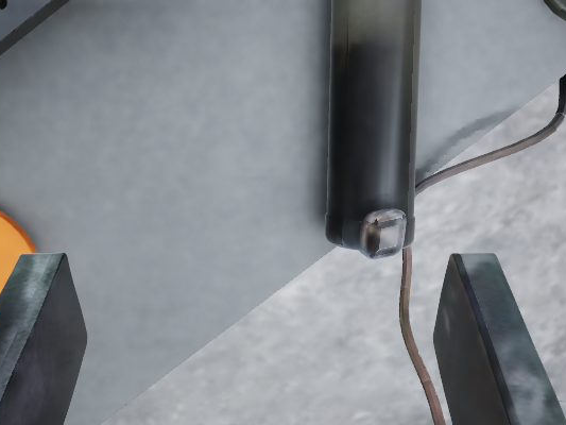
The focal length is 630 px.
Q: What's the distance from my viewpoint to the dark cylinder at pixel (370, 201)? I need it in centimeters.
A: 27.2 cm
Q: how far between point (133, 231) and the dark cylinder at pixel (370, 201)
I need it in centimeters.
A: 11.5 cm
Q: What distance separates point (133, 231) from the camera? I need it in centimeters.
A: 30.4 cm
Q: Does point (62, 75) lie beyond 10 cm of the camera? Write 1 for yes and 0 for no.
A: 1
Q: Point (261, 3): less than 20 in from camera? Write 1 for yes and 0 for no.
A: 1
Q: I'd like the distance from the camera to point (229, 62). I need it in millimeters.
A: 296 mm
